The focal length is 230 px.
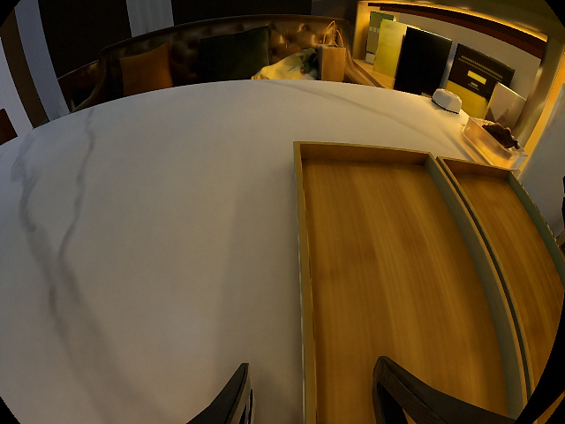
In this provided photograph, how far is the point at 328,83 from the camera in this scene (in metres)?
0.368

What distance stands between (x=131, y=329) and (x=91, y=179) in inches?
7.33

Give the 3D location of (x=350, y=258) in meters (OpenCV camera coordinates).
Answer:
(0.042, 0.029, 0.138)

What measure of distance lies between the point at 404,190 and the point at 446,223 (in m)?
0.046

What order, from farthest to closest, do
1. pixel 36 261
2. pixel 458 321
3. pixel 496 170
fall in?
pixel 496 170, pixel 36 261, pixel 458 321

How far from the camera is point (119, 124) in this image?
28.0 centimetres

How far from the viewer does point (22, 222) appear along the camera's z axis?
154 mm

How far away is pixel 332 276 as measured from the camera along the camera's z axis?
0.426 feet

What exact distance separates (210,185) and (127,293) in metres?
0.107

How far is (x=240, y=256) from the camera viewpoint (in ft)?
0.474

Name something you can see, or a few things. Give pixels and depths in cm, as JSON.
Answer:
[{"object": "clear glass container", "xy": [485, 132], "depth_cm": 22.9}]

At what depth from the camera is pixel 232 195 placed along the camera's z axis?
0.180 meters

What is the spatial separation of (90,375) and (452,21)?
991mm

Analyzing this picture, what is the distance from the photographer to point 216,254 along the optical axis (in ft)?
0.475

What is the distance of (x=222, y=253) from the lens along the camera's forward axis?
0.477 ft

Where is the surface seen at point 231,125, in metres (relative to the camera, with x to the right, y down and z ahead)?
(-0.059, -0.100, 0.254)

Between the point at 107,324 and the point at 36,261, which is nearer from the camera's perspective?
the point at 107,324

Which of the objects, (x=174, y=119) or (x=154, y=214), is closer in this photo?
(x=154, y=214)
